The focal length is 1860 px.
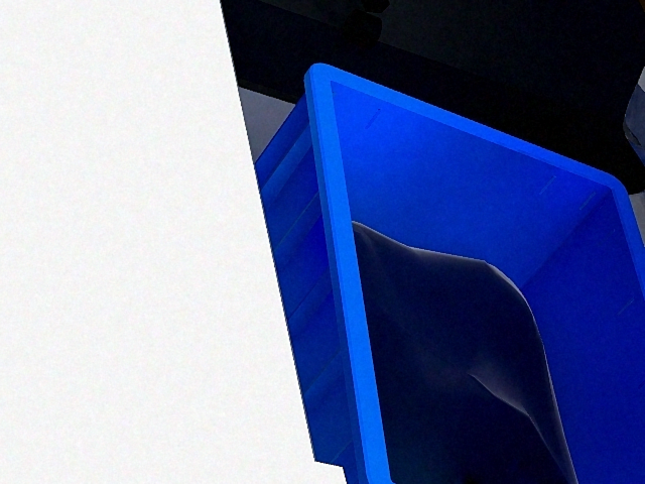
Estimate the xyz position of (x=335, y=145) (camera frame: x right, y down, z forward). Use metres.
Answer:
(0.010, -0.080, 1.541)

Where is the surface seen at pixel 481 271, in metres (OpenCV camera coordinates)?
(0.145, 0.027, 1.693)

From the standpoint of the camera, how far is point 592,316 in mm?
1692

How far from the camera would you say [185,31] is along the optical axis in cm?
143.2

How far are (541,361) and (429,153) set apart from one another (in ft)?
0.696

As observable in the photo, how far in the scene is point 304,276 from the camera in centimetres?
152.8

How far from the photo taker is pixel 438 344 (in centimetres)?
159.0

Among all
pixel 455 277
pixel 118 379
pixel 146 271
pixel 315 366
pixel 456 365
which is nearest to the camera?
pixel 118 379

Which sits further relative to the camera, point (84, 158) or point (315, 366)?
point (315, 366)

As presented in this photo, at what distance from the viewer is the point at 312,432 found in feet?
4.686

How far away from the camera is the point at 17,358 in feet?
3.635

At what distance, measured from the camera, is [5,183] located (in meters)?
1.208

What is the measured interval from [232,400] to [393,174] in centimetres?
55.2

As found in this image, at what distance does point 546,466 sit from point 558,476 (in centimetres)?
1.4

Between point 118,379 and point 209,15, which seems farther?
point 209,15

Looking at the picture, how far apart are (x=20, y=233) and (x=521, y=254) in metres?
0.711

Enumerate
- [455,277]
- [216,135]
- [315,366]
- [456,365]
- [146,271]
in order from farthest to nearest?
[455,277], [456,365], [315,366], [216,135], [146,271]

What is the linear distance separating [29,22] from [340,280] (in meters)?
0.305

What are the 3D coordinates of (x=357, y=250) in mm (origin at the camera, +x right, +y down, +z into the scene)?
(30, 7, 1618)

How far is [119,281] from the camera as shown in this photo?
1.200 meters

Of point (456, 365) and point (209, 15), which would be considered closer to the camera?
point (209, 15)

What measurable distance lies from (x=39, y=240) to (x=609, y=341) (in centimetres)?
64.7

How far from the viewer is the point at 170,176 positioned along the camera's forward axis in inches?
51.23
